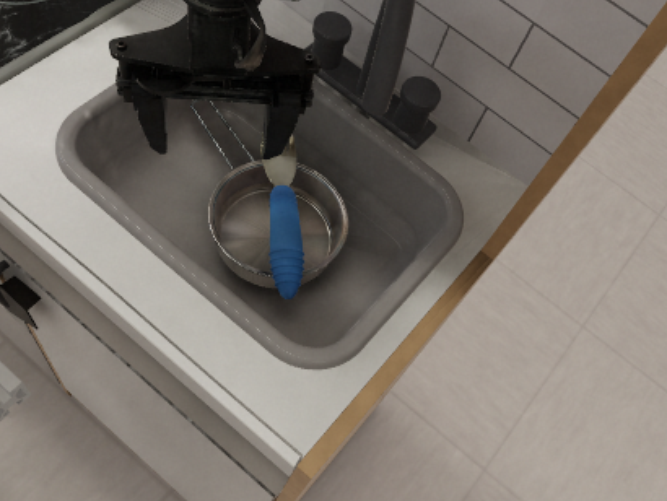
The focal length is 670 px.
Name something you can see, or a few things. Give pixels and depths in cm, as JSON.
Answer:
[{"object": "silver pot", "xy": [248, 244], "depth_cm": 48.7}]

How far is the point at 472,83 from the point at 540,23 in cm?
7.0

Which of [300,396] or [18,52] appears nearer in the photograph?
[300,396]

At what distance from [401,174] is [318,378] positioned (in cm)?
17.0

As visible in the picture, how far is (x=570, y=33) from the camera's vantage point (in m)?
0.401

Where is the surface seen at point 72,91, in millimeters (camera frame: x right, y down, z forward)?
(-177, -107, 464)

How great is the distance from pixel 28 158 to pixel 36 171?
0.037 ft

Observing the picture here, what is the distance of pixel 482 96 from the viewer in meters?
0.472

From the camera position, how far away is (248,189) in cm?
50.8

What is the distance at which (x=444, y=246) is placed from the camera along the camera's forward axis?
447mm

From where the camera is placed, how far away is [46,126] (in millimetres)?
446

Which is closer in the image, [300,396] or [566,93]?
[300,396]

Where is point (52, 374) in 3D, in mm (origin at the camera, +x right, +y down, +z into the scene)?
(-350, 156, 830)

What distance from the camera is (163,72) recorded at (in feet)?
1.140

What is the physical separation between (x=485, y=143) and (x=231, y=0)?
10.12 inches

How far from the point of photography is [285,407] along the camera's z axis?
0.380m

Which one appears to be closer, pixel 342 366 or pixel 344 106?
pixel 342 366

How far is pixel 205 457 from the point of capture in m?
0.526
